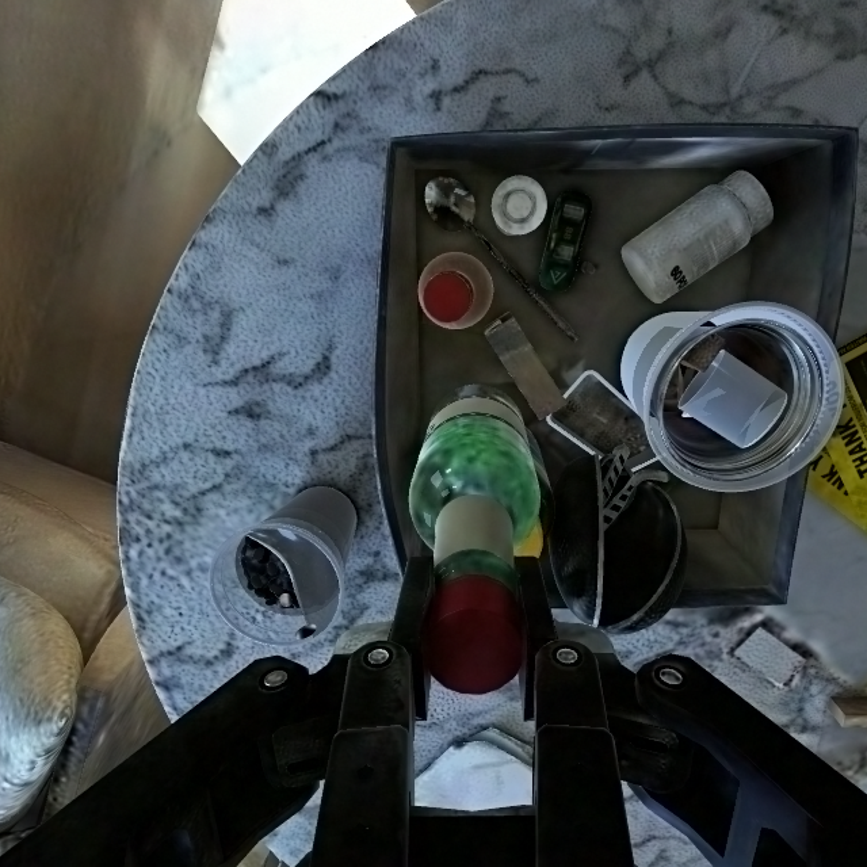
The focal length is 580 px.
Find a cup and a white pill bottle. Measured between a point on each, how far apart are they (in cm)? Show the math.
Cup: pixel (312, 573), depth ≈ 40.1 cm
White pill bottle: pixel (664, 255), depth ≈ 40.3 cm
Offset in the image plane ≈ 33.1 cm
Depth offset = 40.3 - 40.1 = 0.2 cm
Distance = √(offset in the image plane² + depth offset²) = √(33.1² + 0.2²) = 33.1 cm
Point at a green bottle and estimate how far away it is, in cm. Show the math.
Pixel: (482, 451)
Edges: (410, 484), (540, 495)
Size in the image = √((540 - 410)² + (495 - 484)²) = 130 px
Real size ≈ 4.6 cm
Distance = focal length · real size / size in the image = 580 · 4.6 / 130 = 20.5 cm
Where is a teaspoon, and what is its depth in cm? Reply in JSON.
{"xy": [453, 216], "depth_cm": 44.2}
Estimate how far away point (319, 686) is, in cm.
11.1
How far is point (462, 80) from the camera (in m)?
0.42
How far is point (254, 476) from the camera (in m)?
0.51
